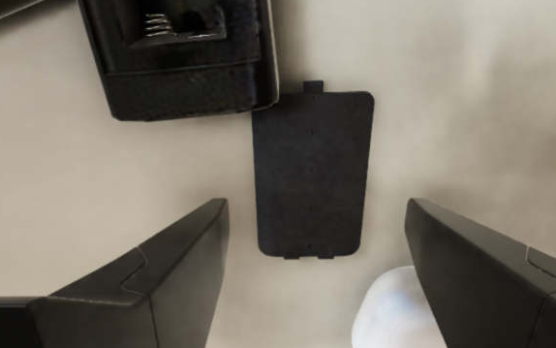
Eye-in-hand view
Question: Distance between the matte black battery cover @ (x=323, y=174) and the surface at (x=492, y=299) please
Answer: 61 millimetres

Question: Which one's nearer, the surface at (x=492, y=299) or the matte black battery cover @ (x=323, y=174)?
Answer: the surface at (x=492, y=299)

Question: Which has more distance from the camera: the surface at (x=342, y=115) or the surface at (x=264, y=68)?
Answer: the surface at (x=342, y=115)

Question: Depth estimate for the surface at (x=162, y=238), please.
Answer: 80 millimetres

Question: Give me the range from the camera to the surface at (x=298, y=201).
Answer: 126 millimetres

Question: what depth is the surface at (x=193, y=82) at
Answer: 89 millimetres

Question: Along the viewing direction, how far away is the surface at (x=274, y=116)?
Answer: 113 millimetres

